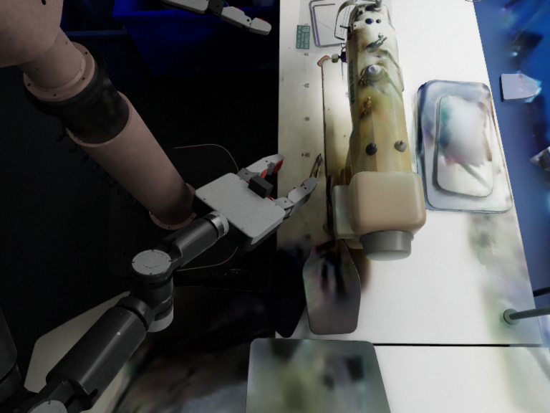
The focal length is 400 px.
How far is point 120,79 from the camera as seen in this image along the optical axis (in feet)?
6.21

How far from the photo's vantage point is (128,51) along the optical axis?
67.25 inches

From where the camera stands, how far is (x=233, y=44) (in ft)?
5.00

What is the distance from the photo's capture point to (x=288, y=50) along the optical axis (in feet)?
3.56

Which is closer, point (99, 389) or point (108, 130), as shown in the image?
point (99, 389)

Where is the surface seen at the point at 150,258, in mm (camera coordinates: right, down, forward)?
(-185, 77, 588)

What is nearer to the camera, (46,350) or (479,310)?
(479,310)

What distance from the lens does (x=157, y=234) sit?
1443mm

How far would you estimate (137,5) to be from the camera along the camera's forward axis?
1.55 metres

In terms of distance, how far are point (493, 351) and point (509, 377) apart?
5.3cm

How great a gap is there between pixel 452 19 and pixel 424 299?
2.528ft

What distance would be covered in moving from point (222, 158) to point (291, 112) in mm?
574

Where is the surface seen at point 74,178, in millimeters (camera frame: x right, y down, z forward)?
(-927, -131, 1830)

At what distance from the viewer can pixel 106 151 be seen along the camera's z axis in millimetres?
917

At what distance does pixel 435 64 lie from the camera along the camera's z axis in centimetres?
104.2

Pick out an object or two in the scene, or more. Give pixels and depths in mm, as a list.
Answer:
- rounded rectangular slab (433, 194): 907 mm

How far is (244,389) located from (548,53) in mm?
1303

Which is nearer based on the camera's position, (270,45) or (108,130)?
(108,130)
